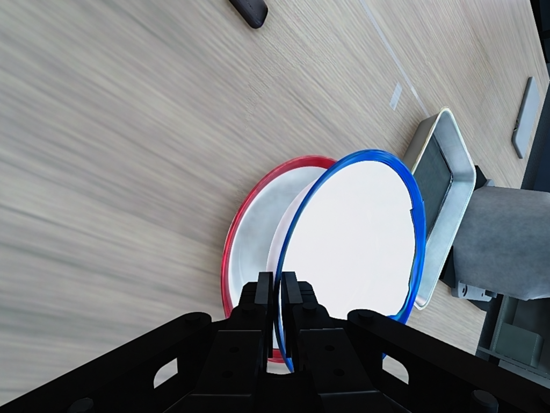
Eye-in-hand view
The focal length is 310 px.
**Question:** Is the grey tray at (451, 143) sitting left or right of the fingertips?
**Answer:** right

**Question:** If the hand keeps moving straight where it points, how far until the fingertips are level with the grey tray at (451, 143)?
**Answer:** 231 millimeters

